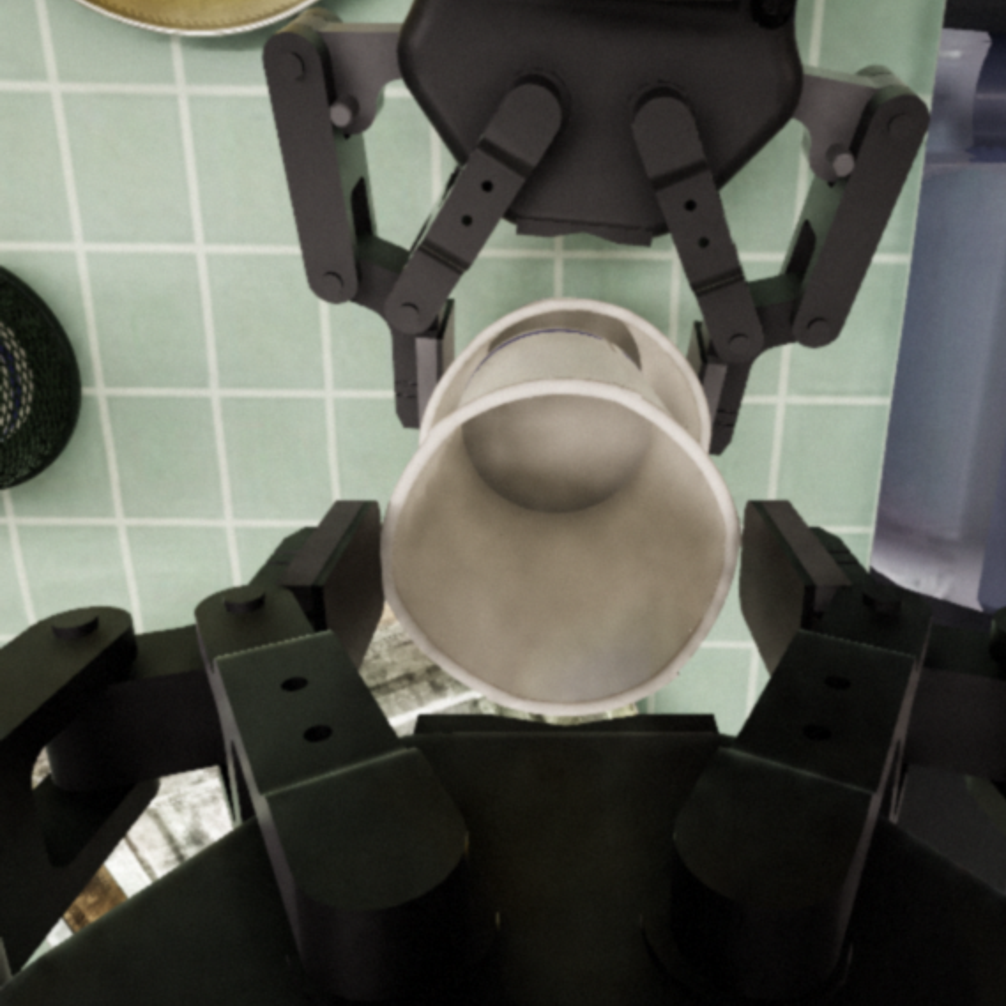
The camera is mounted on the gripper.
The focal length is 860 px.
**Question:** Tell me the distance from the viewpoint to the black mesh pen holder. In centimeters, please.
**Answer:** 28.6

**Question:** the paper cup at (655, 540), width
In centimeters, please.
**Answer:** 6.3

